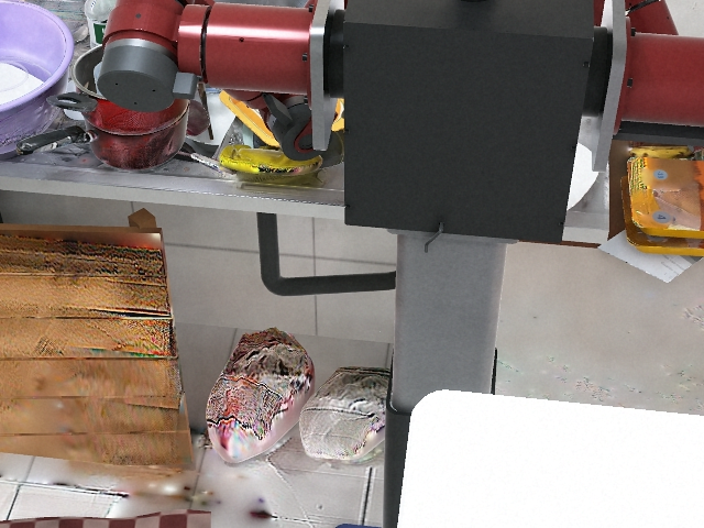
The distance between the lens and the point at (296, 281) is 2.63 m.
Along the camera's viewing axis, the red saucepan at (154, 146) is 2.11 m out.
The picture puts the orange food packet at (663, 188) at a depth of 2.18 m.
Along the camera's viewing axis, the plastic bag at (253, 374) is 2.73 m out.
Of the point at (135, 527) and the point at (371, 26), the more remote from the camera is the point at (135, 527).
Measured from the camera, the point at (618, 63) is 1.45 m away.
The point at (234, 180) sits 2.13 m from the camera.
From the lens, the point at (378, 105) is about 1.53 m away.
